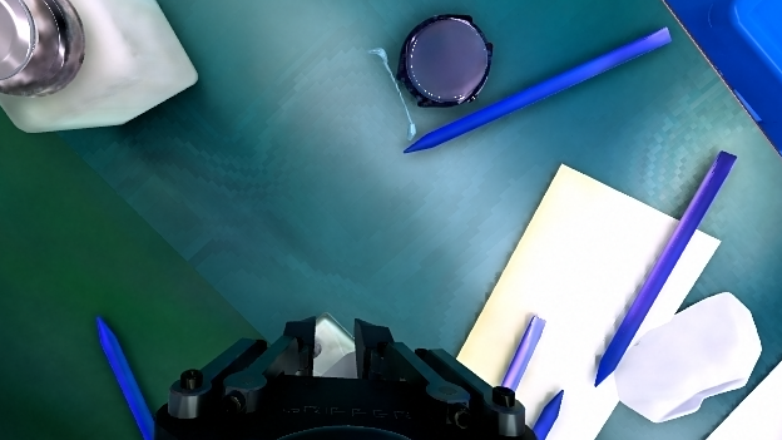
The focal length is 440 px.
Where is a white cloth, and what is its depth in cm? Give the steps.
Pixel: (694, 366)
Edge pixels: (619, 397), (755, 325)
Size in the image = √((755 - 619)² + (397 - 325)²) = 154 px
True size ≈ 9.0 cm
Depth = focal length × true size / size in the image = 440 × 9.0 / 154 = 25.7 cm
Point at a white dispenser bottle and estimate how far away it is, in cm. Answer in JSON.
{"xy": [123, 73], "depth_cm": 16.4}
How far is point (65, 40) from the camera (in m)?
0.148
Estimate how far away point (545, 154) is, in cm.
25.0
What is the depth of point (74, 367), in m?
0.275
